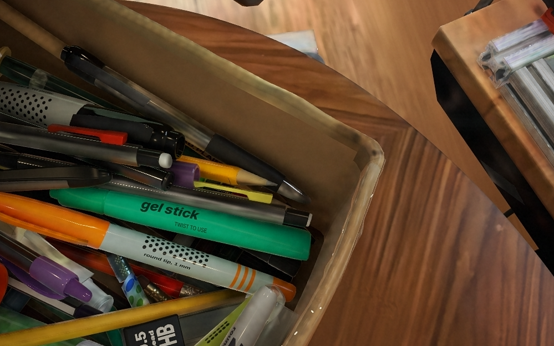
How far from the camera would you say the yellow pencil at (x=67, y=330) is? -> approx. 0.236 meters
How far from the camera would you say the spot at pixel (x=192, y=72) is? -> approx. 0.248 meters
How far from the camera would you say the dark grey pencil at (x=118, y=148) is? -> approx. 0.253 meters
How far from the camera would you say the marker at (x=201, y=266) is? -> approx. 0.263 meters
